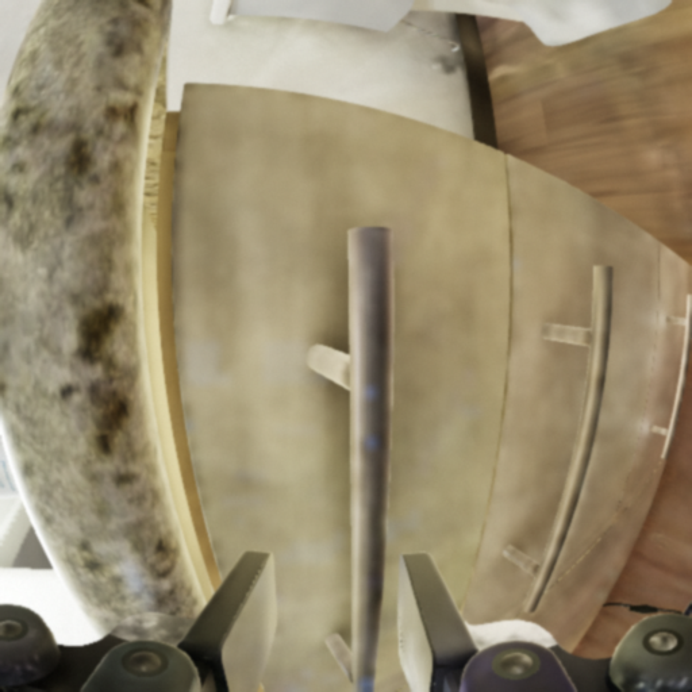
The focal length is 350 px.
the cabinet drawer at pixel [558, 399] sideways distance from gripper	right by 0.125 m
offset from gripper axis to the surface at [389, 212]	right by 0.017 m, up by 0.105 m
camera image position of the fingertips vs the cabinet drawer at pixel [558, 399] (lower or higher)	lower
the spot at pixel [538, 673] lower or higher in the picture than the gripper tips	lower
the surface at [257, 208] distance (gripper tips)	0.100 m
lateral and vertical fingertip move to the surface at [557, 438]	right by 0.132 m, up by 0.016 m
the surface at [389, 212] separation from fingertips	0.110 m
